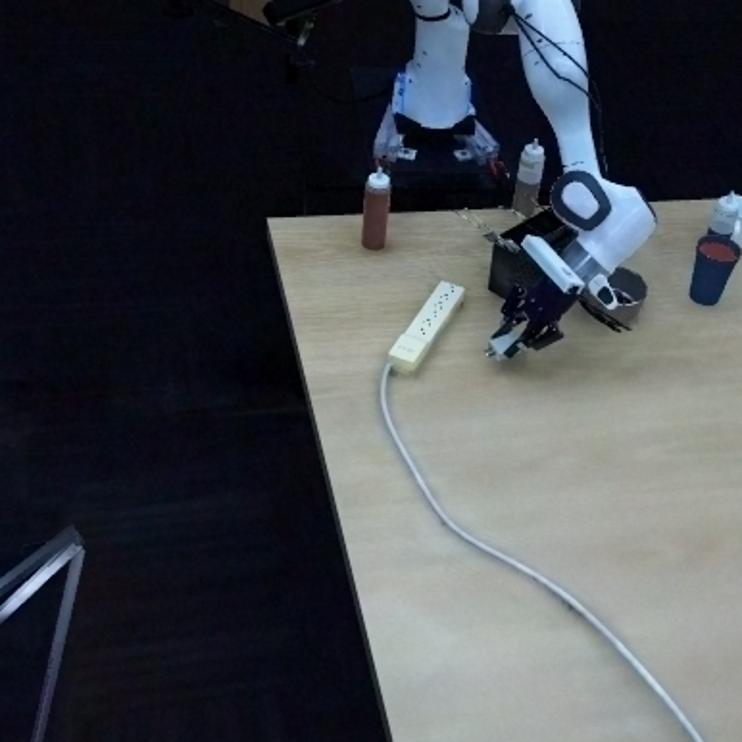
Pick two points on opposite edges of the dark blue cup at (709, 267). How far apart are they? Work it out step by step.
Physical size: about 13.6 cm
Edges: (694, 299), (725, 236)
Size in the image = sqrt((725 - 694)^2 + (299 - 236)^2) = 70 px
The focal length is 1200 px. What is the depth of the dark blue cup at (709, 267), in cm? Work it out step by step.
Distance = focal length * physical size / size in the image = 1200 * 13.6 / 70 = 233.1 cm
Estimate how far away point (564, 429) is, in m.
2.041
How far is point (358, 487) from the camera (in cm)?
188.1
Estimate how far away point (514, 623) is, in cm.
172.1
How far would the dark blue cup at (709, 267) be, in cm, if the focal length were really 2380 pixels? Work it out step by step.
Distance = focal length * physical size / size in the image = 2380 * 13.6 / 70 = 462.4 cm
